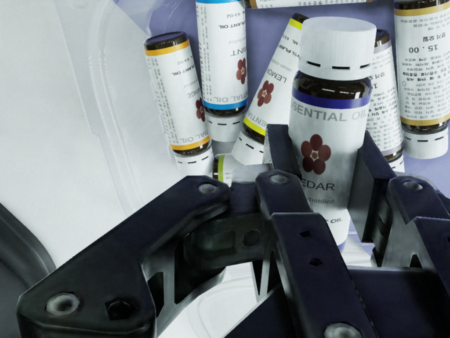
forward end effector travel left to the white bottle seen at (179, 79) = 3.5 inches
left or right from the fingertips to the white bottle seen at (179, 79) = Left
